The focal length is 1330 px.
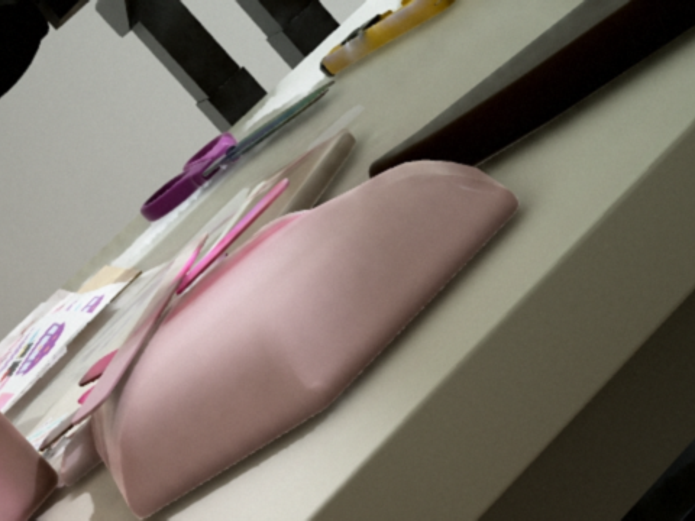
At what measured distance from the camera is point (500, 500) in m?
0.327

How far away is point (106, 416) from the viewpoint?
0.351 meters

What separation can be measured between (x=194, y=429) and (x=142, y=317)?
0.287 ft

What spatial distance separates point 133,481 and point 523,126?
0.424ft

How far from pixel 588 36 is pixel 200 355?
0.119 meters

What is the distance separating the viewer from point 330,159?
495 mm

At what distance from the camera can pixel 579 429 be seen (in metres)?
0.333

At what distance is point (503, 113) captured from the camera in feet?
1.098

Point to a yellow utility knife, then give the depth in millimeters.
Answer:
(368,38), 699 millimeters

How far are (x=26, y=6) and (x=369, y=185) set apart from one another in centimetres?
80.1

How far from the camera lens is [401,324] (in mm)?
284

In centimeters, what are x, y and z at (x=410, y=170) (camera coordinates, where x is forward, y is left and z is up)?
(31.2, -1.5, 2.1)

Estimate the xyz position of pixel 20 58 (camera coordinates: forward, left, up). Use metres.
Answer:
(1.100, 0.269, 0.167)

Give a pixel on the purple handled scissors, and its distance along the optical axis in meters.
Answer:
[200, 171], 0.768 meters

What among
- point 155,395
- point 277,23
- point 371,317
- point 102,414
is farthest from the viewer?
point 277,23

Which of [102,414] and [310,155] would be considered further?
[310,155]

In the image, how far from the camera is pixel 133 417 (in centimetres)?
31.5

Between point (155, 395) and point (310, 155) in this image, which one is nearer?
point (155, 395)

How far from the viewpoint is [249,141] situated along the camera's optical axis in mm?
736
